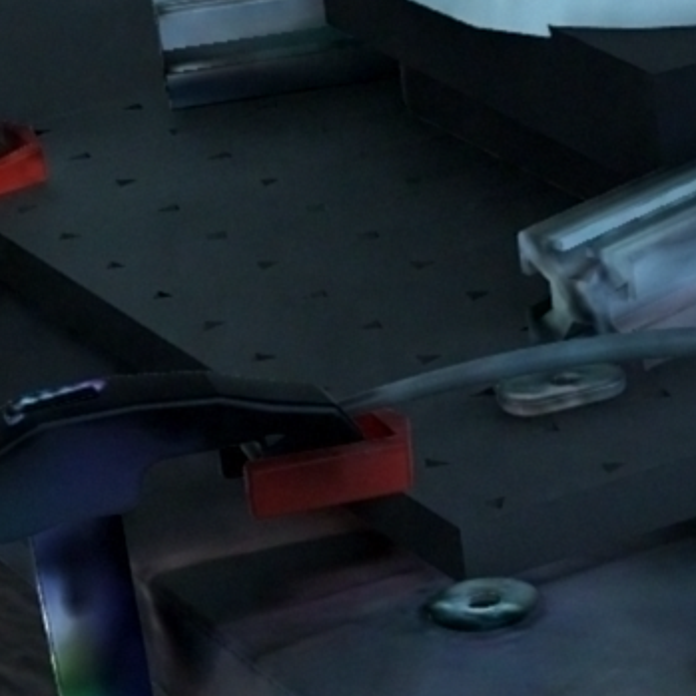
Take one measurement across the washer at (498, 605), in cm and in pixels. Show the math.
Actual size ≈ 2.1 cm
Edge pixels: (427, 605), (538, 605)
Apparent size = 538 - 427 = 111 px
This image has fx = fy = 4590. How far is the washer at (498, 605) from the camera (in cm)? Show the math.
Distance from the camera = focal length * actual size / apparent size = 4590 * 2.1 / 111 = 86.8 cm
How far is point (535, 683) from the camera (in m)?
0.824
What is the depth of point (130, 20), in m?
1.241
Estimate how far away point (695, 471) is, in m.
0.882
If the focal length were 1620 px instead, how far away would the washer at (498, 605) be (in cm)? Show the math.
Distance from the camera = focal length * actual size / apparent size = 1620 * 2.1 / 111 = 30.6 cm
